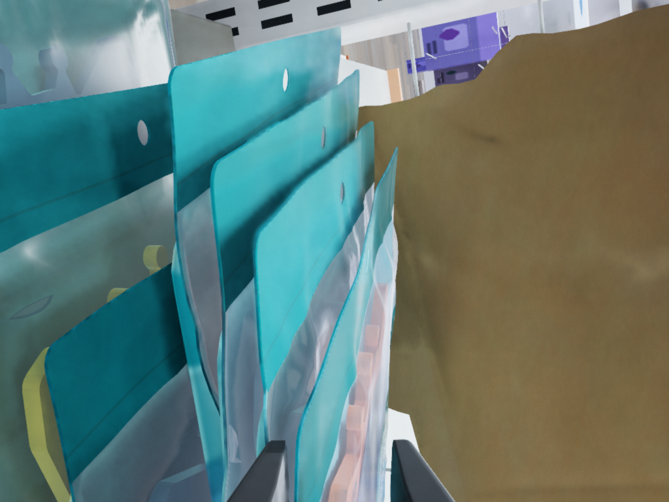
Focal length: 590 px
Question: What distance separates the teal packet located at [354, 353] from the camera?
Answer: 15.7 centimeters

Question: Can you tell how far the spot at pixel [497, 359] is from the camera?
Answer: 32.9 centimeters

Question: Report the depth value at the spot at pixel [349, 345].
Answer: 14.9 centimeters

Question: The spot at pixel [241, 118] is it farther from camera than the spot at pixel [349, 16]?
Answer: Nope

